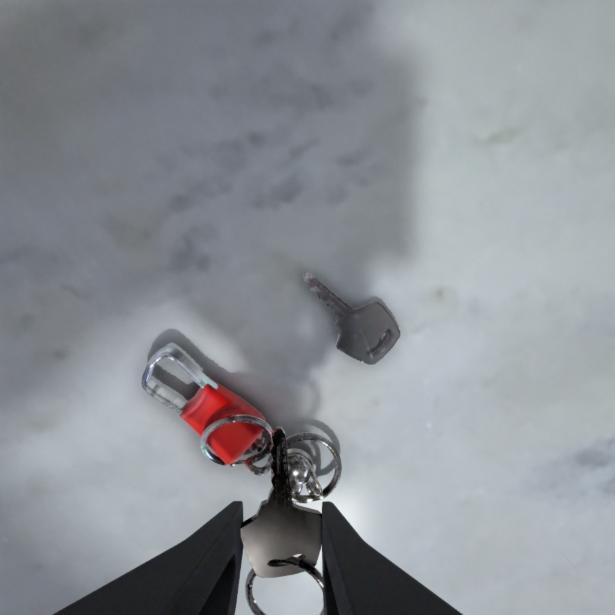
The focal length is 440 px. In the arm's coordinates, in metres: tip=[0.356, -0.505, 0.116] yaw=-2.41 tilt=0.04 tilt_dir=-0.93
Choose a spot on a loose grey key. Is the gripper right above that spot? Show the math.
Loose grey key: at (368, 328)
Where the gripper would land: (289, 441)
Offset right in the picture ≈ 0.032 m
Offset up in the picture ≈ 0.049 m
Picture right, in the arm's axes = (cos(yaw), sin(yaw)) = (cos(-2.41), sin(-2.41)) = (-0.744, -0.668)
Picture up, in the arm's axes = (-sin(yaw), cos(yaw)) = (0.668, -0.744)
Move = offset right * picture right + offset up * picture up = 0.032 * (-0.744, -0.668) + 0.049 * (0.668, -0.744) = (0.009, -0.058) m
Goal = tip + move = (0.356, -0.505) + (0.009, -0.058) = (0.365, -0.563) m
Distance to move = sqrt(0.009^2 + (-0.058)^2) = 0.059 m
Lined up (within 0.02 m)? 0.059 >= 0.02, so no
